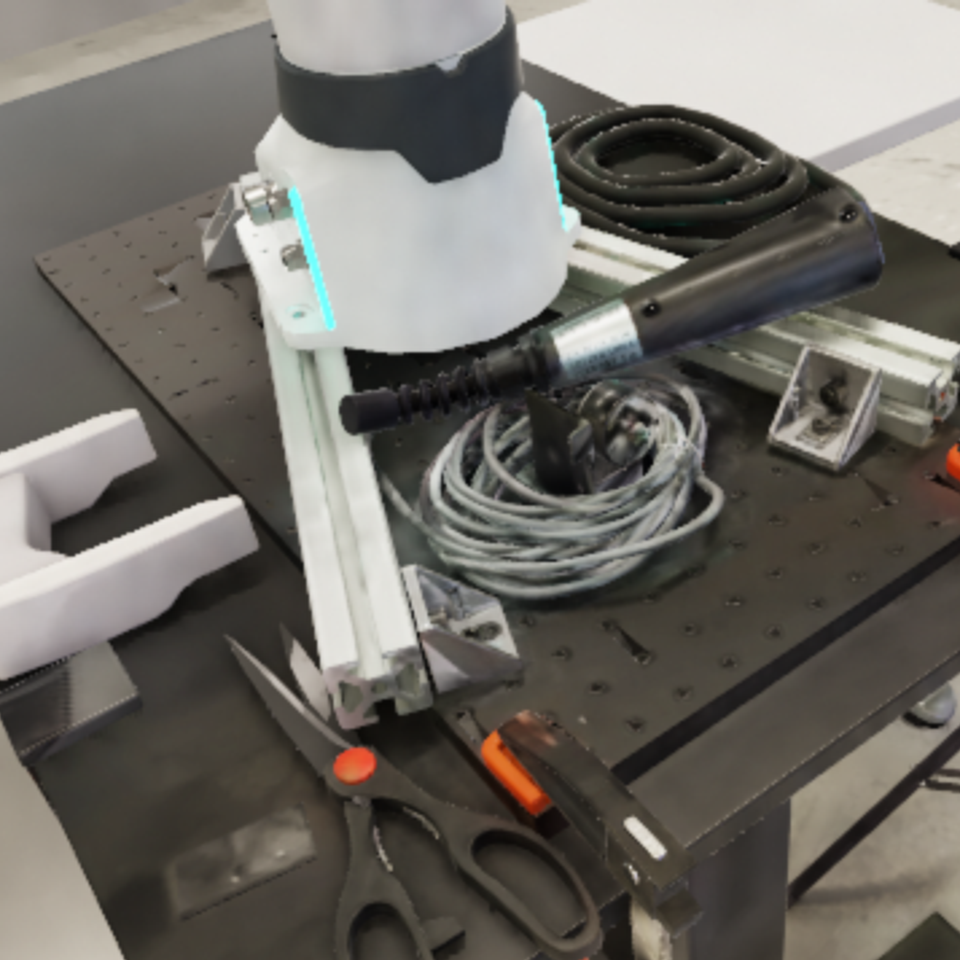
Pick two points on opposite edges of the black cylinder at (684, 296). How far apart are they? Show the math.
Physical size ≈ 27.0 cm
Edges: (339, 415), (876, 230)
Apparent size = √((876 − 339)² + (415 − 230)²) = 568 px
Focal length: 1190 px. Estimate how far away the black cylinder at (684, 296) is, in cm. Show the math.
Distance from the camera = focal length × physical size ÷ apparent size = 1190 × 27.0 ÷ 568 = 56.6 cm
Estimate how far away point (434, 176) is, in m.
0.564
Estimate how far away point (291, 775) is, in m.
0.486
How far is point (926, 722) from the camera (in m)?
1.326
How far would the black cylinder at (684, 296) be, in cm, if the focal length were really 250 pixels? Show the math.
Distance from the camera = focal length × physical size ÷ apparent size = 250 × 27.0 ÷ 568 = 11.9 cm
